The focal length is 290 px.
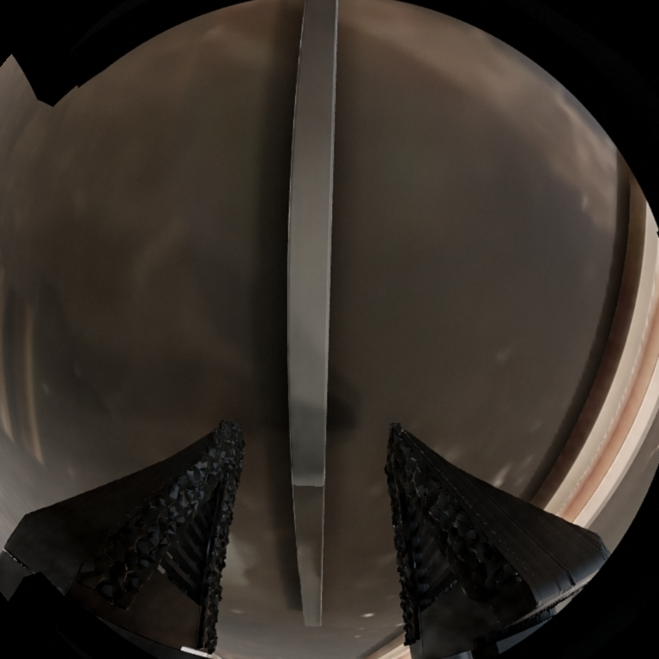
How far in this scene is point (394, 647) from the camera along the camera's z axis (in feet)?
0.539

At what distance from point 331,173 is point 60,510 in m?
0.103

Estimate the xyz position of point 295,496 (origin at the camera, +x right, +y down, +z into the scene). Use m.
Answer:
(-0.013, 0.066, 0.101)

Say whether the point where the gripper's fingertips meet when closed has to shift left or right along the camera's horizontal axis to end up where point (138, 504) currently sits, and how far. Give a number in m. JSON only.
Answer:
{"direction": "left", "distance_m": 0.029}

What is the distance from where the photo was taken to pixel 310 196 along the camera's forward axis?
77mm

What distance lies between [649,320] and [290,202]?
0.185 m

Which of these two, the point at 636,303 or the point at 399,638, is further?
the point at 399,638

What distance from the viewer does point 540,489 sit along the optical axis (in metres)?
0.120

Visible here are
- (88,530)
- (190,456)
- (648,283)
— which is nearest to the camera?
(88,530)

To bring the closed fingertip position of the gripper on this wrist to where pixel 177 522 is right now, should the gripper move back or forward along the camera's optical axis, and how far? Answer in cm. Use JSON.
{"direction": "back", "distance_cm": 4.9}

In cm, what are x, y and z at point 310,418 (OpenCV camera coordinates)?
(-0.6, 2.9, 9.2)

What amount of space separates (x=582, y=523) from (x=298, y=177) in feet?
0.797

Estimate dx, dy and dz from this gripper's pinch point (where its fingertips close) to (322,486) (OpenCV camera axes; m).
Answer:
(0.003, 0.021, 0.003)

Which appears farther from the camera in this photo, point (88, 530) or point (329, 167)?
point (329, 167)

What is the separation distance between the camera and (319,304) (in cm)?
8.4

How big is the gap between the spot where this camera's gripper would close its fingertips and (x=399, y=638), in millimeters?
294

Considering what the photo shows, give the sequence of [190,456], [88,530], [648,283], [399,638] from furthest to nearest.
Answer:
[399,638] → [648,283] → [190,456] → [88,530]

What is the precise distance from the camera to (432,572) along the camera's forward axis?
5.3 centimetres

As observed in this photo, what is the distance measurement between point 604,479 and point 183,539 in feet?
0.661

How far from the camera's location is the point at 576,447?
0.347 ft

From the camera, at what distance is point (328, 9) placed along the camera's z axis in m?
0.059

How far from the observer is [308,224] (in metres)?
0.079

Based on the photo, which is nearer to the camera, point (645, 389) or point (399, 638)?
point (645, 389)

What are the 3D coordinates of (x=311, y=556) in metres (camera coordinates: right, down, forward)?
(-0.009, 0.110, 0.111)

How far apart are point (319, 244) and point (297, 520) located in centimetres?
10.8

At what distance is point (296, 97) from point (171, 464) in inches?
4.28

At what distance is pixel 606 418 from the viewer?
3.86 inches
